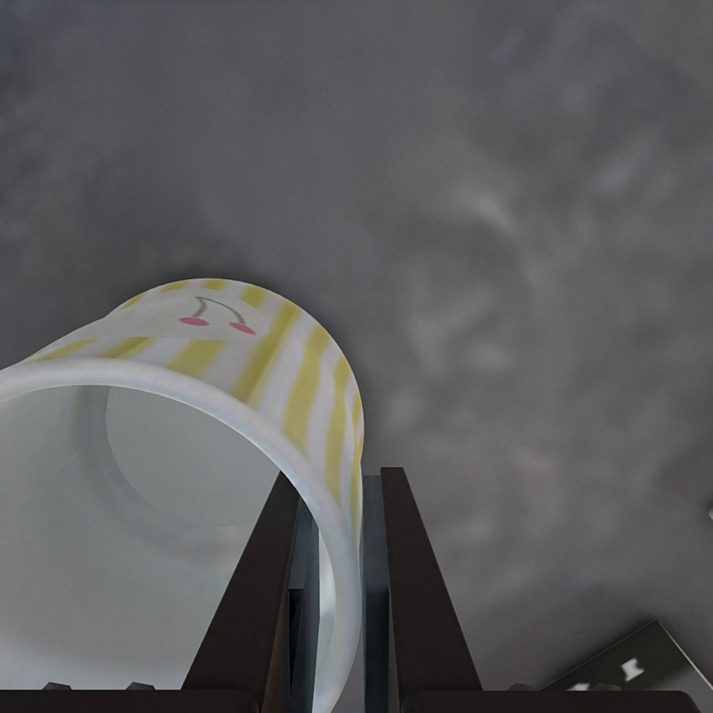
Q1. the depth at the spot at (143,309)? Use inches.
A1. About 5.9 in

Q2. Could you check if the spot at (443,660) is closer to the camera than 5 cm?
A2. No

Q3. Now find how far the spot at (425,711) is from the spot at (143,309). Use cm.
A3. About 10.5 cm

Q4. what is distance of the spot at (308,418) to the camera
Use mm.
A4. About 129 mm

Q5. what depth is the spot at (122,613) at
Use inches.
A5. About 6.8 in

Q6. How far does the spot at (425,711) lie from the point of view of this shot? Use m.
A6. About 0.068 m

